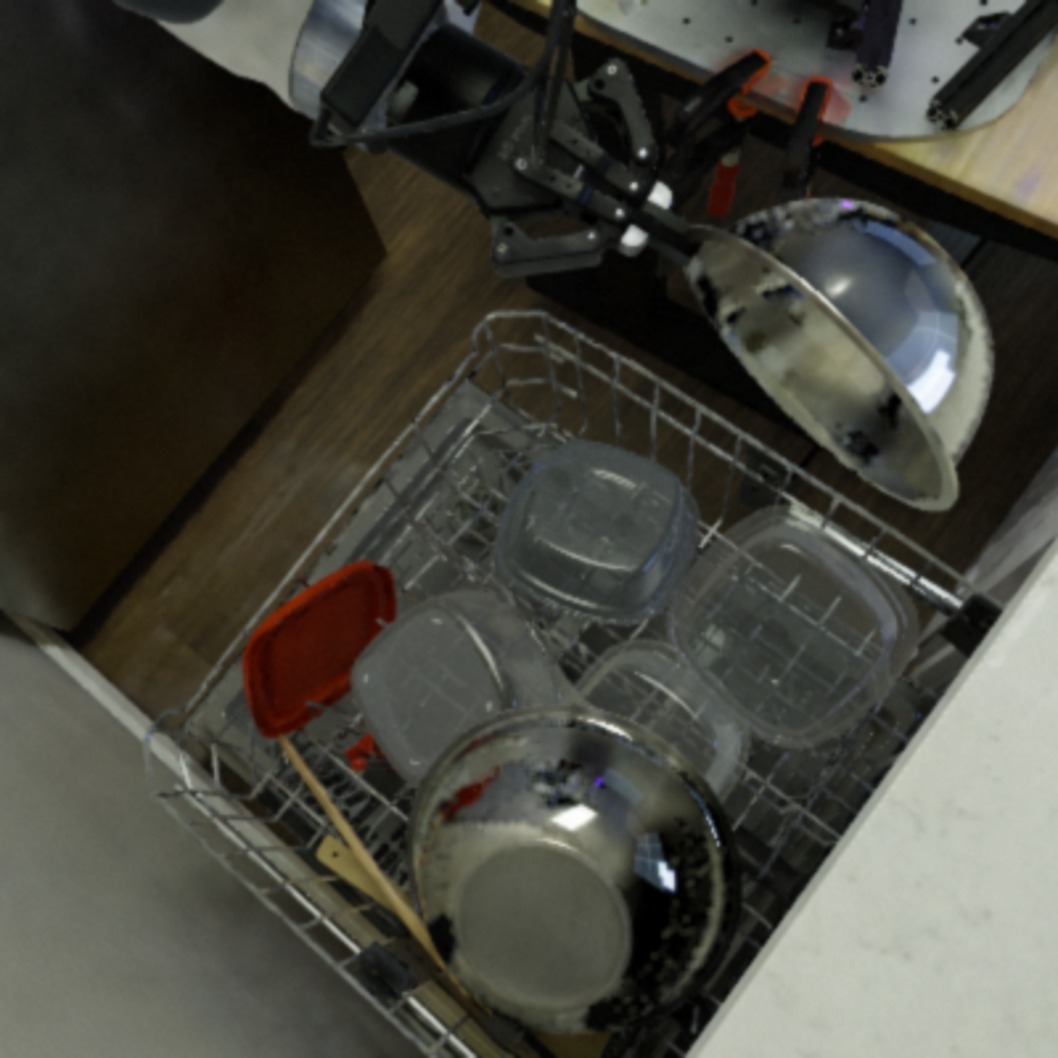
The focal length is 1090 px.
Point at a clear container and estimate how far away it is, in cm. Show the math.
Pixel: (765, 625)
Edge pixels: (711, 546), (872, 707)
Size in the image = √((872 − 711)² + (707 − 546)²) = 228 px
Physical size ≈ 18.1 cm
Distance = focal length × physical size ÷ size in the image = 1090 × 18.1 ÷ 228 = 86.5 cm
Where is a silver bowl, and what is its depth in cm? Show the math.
Pixel: (866, 300)
Edge pixels: (751, 217), (972, 438)
Size in the image = √((972 − 751)² + (438 − 217)²) = 313 px
Physical size ≈ 15.4 cm
Distance = focal length × physical size ÷ size in the image = 1090 × 15.4 ÷ 313 = 53.6 cm
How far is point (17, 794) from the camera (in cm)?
101.5
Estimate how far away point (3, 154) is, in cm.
102.1
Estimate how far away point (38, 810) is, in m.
1.018
